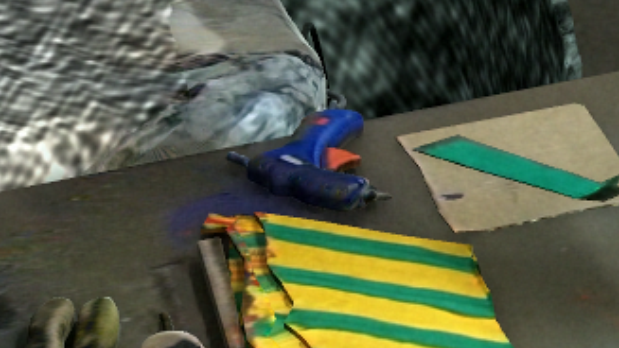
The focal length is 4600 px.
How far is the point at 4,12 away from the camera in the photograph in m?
3.894

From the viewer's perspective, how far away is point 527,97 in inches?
149.05

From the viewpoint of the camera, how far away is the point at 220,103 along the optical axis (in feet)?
12.312

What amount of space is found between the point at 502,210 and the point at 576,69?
250mm

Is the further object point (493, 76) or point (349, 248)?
point (493, 76)

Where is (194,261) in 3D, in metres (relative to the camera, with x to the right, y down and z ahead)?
(-0.090, 0.069, 3.594)

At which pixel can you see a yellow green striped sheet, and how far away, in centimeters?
(271,313), 349.1 centimeters

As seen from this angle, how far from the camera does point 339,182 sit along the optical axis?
363.5 centimetres

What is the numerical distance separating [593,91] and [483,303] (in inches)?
14.32

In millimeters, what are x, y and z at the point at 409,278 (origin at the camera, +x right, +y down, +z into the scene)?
(77, 80, 3515)

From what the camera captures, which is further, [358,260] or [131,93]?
[131,93]

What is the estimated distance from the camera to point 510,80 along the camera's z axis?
4.023 m

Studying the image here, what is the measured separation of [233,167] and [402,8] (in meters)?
0.494

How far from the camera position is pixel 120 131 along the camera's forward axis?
3.729 metres

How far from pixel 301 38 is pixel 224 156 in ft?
0.571

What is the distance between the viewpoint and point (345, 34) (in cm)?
418.0

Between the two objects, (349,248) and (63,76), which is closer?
(349,248)

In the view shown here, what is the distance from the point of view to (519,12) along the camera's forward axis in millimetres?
3959
